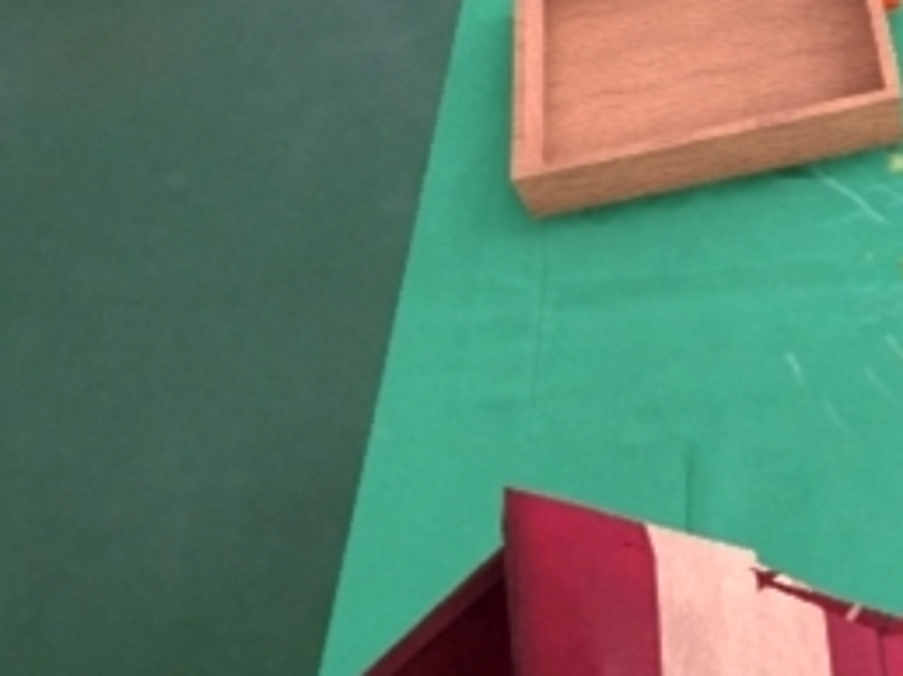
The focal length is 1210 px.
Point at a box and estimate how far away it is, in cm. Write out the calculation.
Location: (680, 12)
Edges: (514, 81), (902, 1)
Span in the image = √((902 - 514)² + (81 - 1)²) = 396 px
Real span ≈ 24.8 cm
Depth = focal length × real span / span in the image = 1210 × 24.8 / 396 = 75.8 cm
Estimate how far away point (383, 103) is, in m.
1.925
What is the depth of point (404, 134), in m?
1.873
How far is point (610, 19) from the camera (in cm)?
84.3
